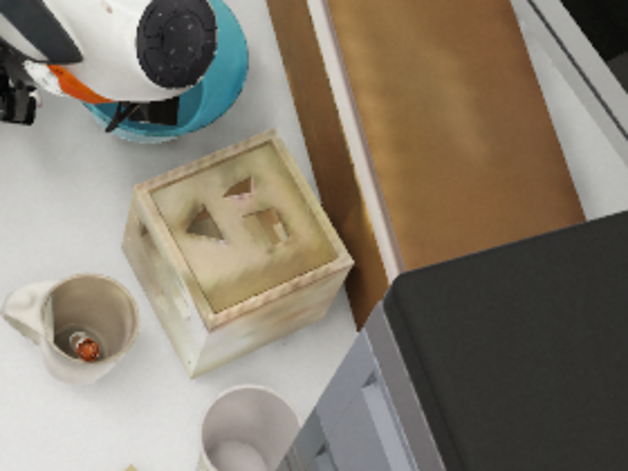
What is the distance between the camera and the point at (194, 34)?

About 110cm

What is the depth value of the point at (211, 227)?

About 155cm

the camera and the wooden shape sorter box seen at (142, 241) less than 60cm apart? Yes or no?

No

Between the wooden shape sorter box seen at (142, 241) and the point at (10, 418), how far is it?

About 20cm

